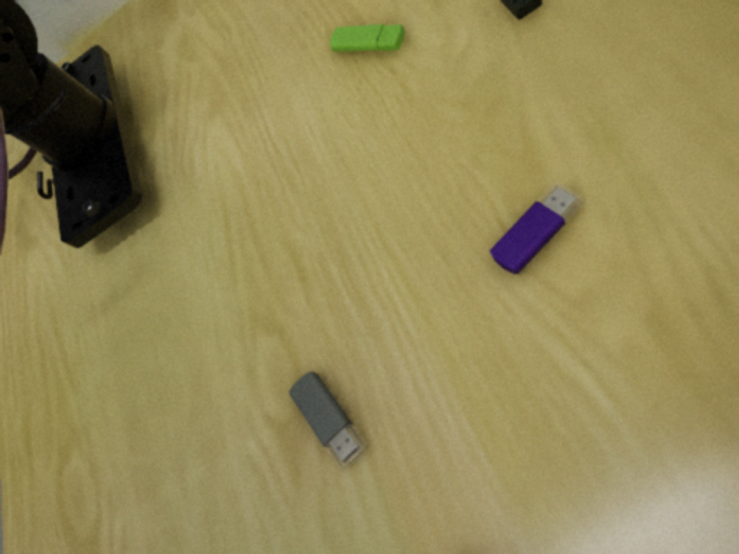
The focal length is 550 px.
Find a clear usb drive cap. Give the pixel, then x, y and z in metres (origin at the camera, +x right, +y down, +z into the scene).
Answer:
(566, 205), at (0.101, -0.037, 0.284)

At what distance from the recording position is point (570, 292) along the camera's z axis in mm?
275

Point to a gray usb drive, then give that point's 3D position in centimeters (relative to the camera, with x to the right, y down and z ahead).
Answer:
(313, 388), at (-3.0, 6.1, 30.2)

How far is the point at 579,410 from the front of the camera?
25.3 centimetres

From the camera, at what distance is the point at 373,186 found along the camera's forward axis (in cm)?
34.9

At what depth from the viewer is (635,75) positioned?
0.305m

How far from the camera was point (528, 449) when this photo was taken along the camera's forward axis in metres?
0.255

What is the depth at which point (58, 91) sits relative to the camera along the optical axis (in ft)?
1.304

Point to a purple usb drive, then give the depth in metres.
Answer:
[517,253], 0.285 metres

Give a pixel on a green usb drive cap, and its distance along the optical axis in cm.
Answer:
(391,36), 38.1 cm

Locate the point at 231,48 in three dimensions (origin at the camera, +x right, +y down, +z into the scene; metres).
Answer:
(-0.116, -0.192, 0.465)

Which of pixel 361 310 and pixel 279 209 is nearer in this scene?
pixel 361 310

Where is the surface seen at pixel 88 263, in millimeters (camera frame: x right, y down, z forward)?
(-220, -11, 434)

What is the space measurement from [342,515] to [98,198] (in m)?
0.288

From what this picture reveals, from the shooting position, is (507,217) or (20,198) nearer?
(507,217)

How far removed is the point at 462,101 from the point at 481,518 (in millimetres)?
240

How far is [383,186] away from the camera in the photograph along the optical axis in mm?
346

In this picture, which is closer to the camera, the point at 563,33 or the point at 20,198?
the point at 563,33

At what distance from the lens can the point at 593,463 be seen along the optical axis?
24.3cm

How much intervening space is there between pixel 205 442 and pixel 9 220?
1.067 ft

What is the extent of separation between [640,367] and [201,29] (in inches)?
17.70
